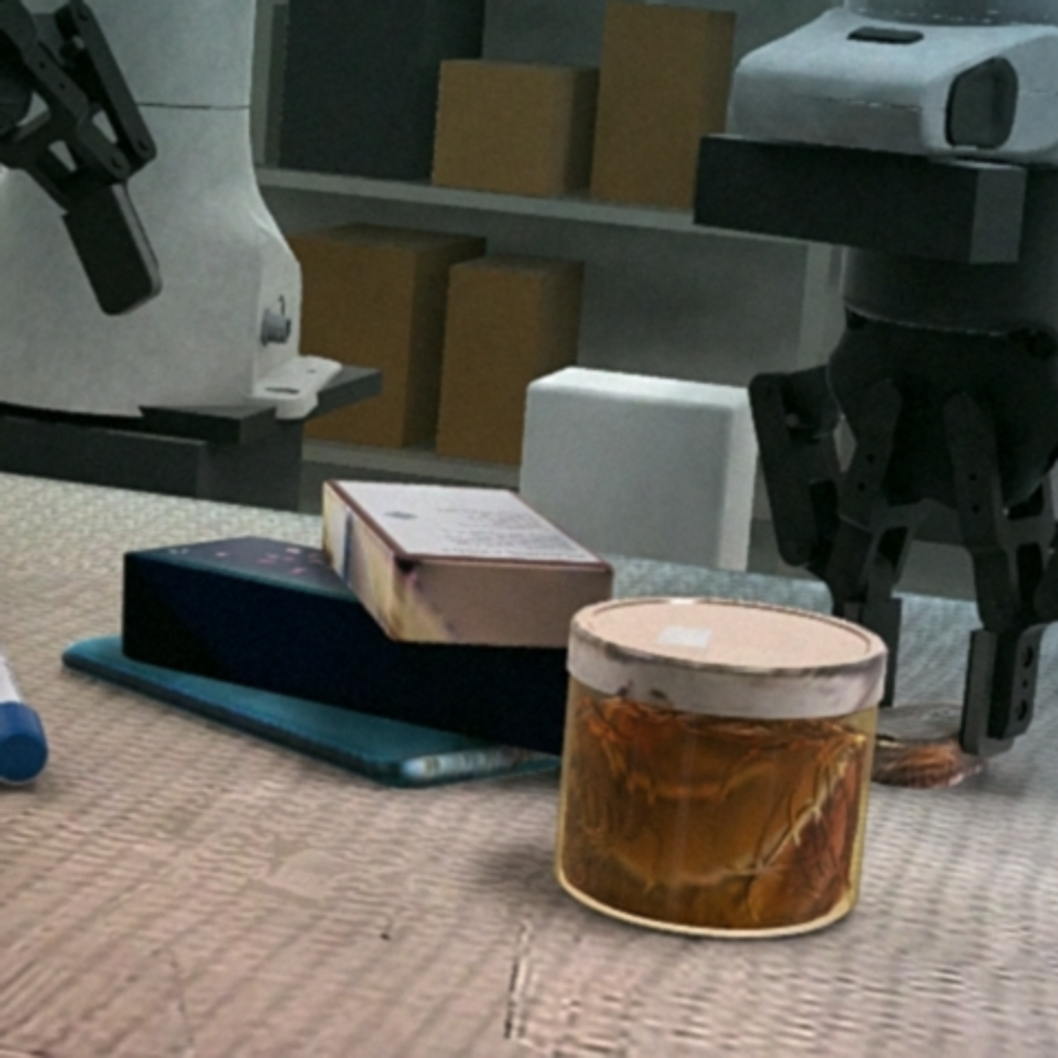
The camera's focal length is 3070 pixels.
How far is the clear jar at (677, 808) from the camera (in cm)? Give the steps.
Actual size ≈ 7.6 cm
Edges: (560, 797), (865, 826)
Size in the image = sqrt((865 - 560)^2 + (826 - 797)^2) = 306 px
Distance = focal length * actual size / size in the image = 3070 * 7.6 / 306 = 76.2 cm
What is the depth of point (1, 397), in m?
1.40
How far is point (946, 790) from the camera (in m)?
0.90
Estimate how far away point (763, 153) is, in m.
0.84
